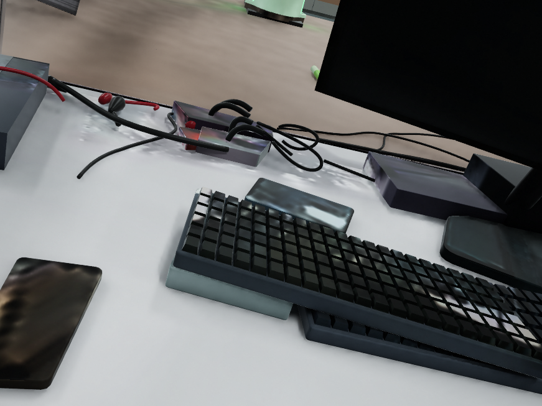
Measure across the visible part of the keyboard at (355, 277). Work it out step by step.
Actual span ≈ 30.0 cm
Endpoints: (184, 225), (530, 331)
Span in pixels = sqrt((530 - 184)^2 + (331 - 225)^2) = 362 px
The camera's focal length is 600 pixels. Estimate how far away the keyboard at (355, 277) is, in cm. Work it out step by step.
Distance from the camera = focal length * actual span / span in pixels = 600 * 30.0 / 362 = 49.7 cm
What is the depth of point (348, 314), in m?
0.482
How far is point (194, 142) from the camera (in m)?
0.747
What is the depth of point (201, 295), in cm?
49.8
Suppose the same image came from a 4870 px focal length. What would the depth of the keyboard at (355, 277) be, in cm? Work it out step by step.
Distance from the camera = focal length * actual span / span in pixels = 4870 * 30.0 / 362 = 403.6 cm
